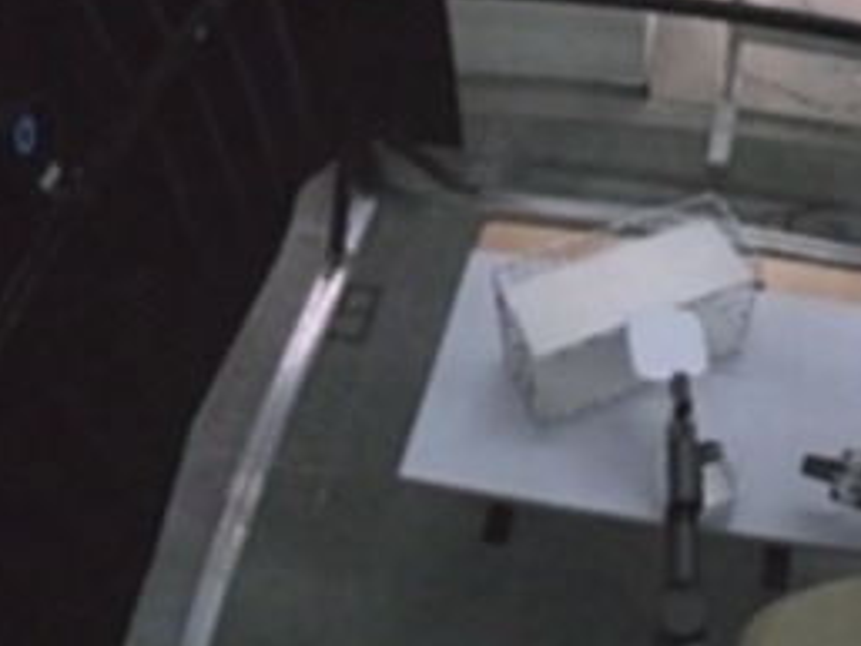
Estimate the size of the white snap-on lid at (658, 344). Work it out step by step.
Physical size ≈ 11.5 cm
Edge pixels: (626, 344), (703, 344)
Size in the image = 703 − 626 = 77 px
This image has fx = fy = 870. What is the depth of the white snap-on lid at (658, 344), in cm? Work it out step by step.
Distance = focal length × physical size ÷ size in the image = 870 × 11.5 ÷ 77 = 129.9 cm
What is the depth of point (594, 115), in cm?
278.7
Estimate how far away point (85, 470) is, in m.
1.608
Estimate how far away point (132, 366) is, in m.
1.739
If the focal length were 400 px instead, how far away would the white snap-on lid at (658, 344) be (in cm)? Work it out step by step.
Distance = focal length × physical size ÷ size in the image = 400 × 11.5 ÷ 77 = 59.7 cm
